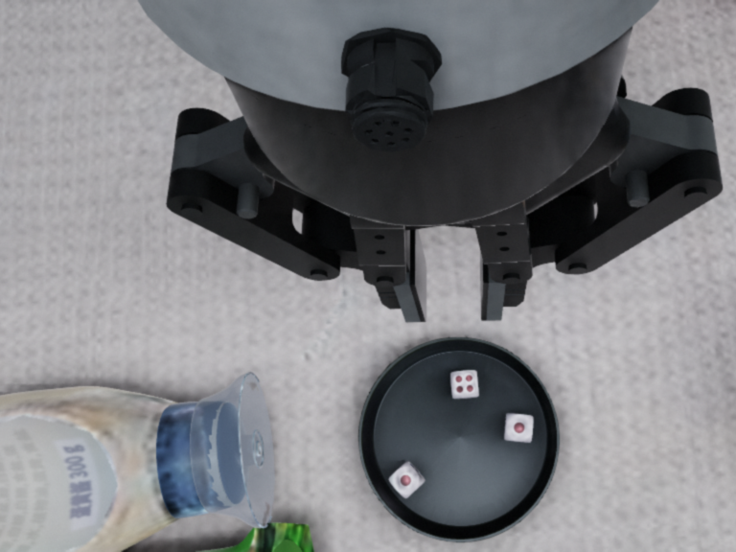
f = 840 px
For this image, determine the depth of the white die at column 402, row 476. Give it in cm.

34.1 centimeters or so.

Does the spot at column 293, row 220 or the spot at column 4, row 433 sit farther from the camera?

It would be the spot at column 293, row 220.

Is the spot at column 37, row 19 farther from the camera than the spot at column 584, row 374, or is it the other way around?

The spot at column 37, row 19 is the more distant one.

Camera distance of the spot at column 52, row 218? Give it in cm.

That's 40.3 centimeters.

How far from the camera would you say the spot at column 679, row 465 is? Give it in cm.

I'd say 34.4 centimeters.

Any idea how far the spot at column 679, row 465 is from the white die at column 402, row 476? Give it in cm.

Roughly 11.6 centimeters.

Give the 3D distance separating the spot at column 37, row 19 and the spot at column 4, row 433. Give it in cm.

Just about 20.9 centimeters.

